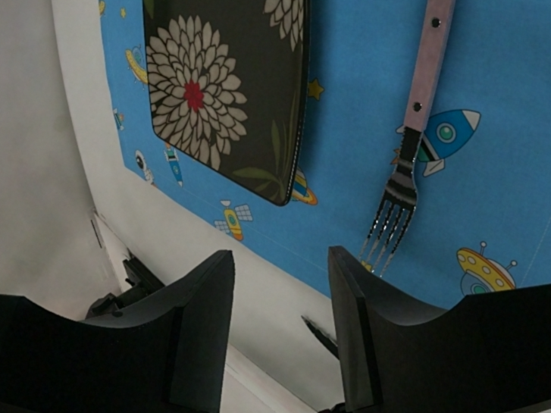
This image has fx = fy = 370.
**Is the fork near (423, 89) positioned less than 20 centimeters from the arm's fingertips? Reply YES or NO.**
YES

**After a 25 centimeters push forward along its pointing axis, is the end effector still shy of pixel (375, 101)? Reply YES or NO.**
NO

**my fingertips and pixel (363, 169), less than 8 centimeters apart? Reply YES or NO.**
NO

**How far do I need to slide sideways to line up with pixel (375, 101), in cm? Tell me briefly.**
5.6 centimeters right, roughly.

